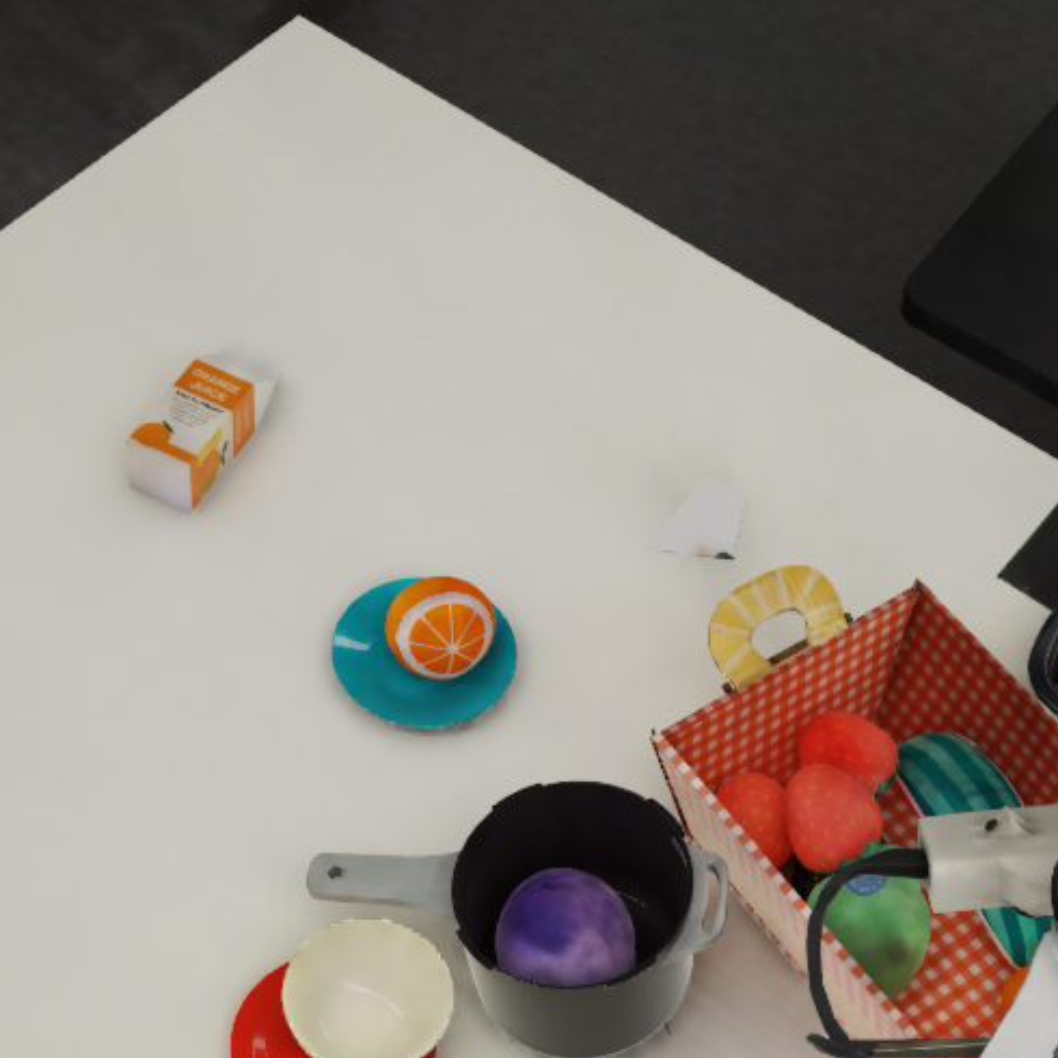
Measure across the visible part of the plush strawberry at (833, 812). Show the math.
True size ≈ 4.5 cm
Edges: (789, 835), (869, 795)
Size in pixels = √((869 - 789)² + (835 - 795)²) = 89 px
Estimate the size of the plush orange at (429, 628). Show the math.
True size ≈ 5.7 cm
Edges: (386, 628), (493, 628)
Size in pixels = 493 - 386 = 107 px
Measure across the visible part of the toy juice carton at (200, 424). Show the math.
True size ≈ 5.4 cm
Edges: (164, 396), (237, 454)
Size in pixels = √((237 - 164)² + (454 - 396)²) = 93 px
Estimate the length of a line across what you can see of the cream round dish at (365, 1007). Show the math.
True size ≈ 7.9 cm
Edges: (282, 997), (453, 997)
Size in pixels = 453 - 282 = 171 px
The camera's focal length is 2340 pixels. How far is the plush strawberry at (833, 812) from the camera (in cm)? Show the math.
Depth = focal length · true size / size in pixels = 2340 · 4.5 / 89 = 118.3 cm
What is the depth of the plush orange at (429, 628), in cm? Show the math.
Depth = focal length · true size / size in pixels = 2340 · 5.7 / 107 = 124.7 cm
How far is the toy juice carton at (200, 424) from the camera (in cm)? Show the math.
Depth = focal length · true size / size in pixels = 2340 · 5.4 / 93 = 135.9 cm
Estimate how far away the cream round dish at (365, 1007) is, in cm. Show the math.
Depth = focal length · true size / size in pixels = 2340 · 7.9 / 171 = 108.1 cm
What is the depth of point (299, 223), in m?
1.445
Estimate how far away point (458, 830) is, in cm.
120.3
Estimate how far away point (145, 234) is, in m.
1.419
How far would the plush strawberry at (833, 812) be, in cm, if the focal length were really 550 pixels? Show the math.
Depth = focal length · true size / size in pixels = 550 · 4.5 / 89 = 27.8 cm
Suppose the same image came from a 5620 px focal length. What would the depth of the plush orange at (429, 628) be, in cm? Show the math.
Depth = focal length · true size / size in pixels = 5620 · 5.7 / 107 = 299.4 cm
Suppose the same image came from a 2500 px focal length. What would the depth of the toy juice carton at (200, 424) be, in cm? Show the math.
Depth = focal length · true size / size in pixels = 2500 · 5.4 / 93 = 145.2 cm
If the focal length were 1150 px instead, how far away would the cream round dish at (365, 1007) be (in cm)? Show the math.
Depth = focal length · true size / size in pixels = 1150 · 7.9 / 171 = 53.1 cm
